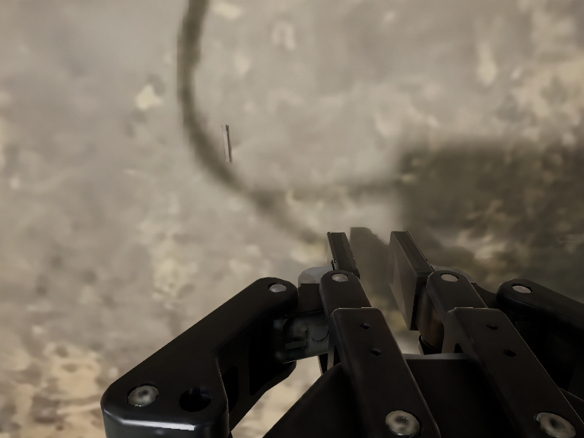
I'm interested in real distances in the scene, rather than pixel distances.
the spot at pixel (401,198) ↔ the spot at pixel (53,373) distance ... 203 mm
the spot at pixel (385,8) depth from viewpoint ... 168 mm
the spot at pixel (417,16) distance from lens ... 169 mm
